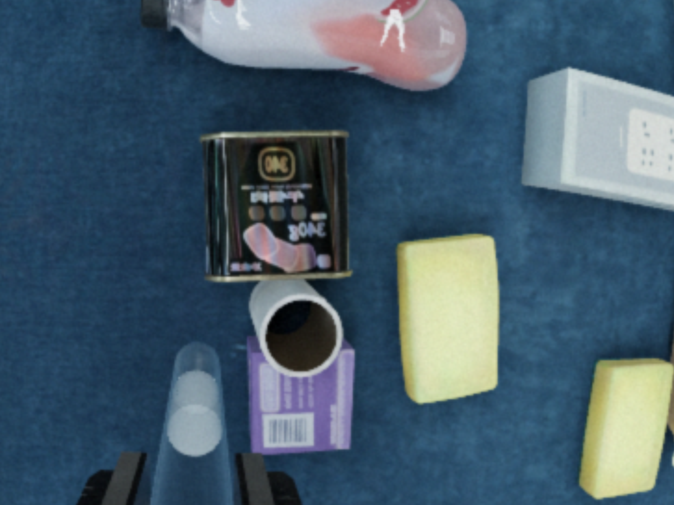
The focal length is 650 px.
Question: What distance separates the yellow sponge @ (437, 323) from the camera? [m] Leave out the unit.
Answer: 0.435

Question: Please report the distance between the lens and the white long box @ (667, 166). [m] Leave out the unit.
Answer: 0.427

Question: distance the white long box @ (667, 166) and the clear tube @ (195, 440)
[m] Leave out the unit.
Answer: 0.396

Question: What's the as-the-crow-flies distance from the yellow sponge @ (437, 323) to pixel (54, 388)? [m] Leave out the unit.
Answer: 0.273

Question: Guess how far the clear tube @ (195, 440) is from the lens. [m] Leave out the unit.
Answer: 0.167

